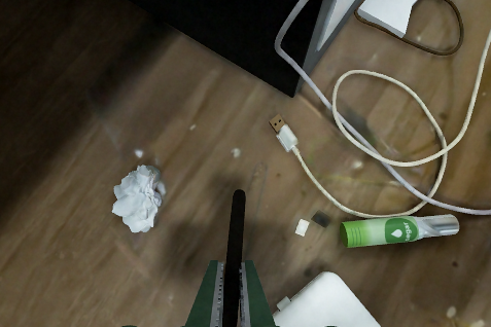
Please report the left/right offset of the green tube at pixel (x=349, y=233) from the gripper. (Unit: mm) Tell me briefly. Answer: Best guess: 86 millimeters right.
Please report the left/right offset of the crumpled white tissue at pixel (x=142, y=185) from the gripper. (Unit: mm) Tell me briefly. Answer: Best guess: 69 millimeters left.
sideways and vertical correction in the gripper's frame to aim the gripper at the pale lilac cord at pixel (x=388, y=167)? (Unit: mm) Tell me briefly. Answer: It's 122 millimeters right and 59 millimeters up.
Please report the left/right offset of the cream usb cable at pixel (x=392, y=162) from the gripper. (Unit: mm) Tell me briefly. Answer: Best guess: 116 millimeters right.
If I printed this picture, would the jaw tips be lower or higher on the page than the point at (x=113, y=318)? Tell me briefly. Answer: The jaw tips are higher in the picture.
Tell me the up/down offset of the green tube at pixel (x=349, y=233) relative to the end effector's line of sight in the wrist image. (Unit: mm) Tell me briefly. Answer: I'd say 11 millimeters up.
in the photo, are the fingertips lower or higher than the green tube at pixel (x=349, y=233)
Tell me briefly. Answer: In the photo, the fingertips appear lower than the green tube at pixel (x=349, y=233).
